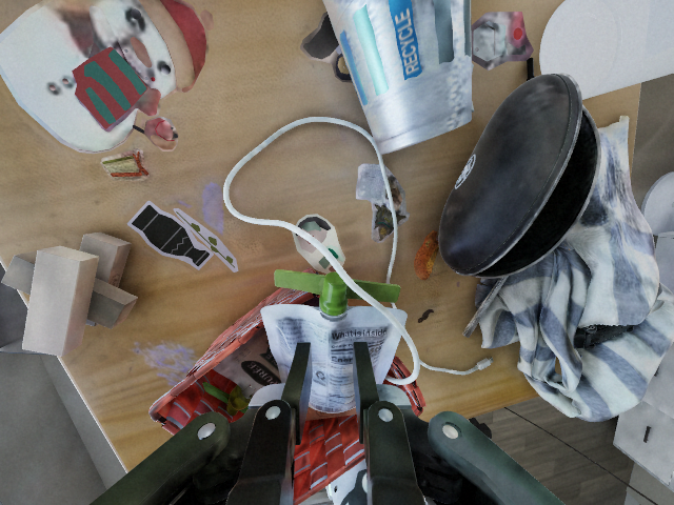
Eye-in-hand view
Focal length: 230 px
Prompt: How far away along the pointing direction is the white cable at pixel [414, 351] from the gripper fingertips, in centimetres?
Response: 1.2 centimeters

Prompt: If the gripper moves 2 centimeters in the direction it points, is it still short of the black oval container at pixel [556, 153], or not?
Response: Yep

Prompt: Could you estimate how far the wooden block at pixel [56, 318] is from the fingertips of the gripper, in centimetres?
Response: 19.5 centimeters

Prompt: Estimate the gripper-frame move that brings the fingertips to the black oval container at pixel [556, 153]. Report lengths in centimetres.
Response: Right by 13.9 centimeters, then up by 11.2 centimeters, then forward by 4.4 centimeters

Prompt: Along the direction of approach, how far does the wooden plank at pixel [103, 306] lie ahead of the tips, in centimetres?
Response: 5.4 centimeters

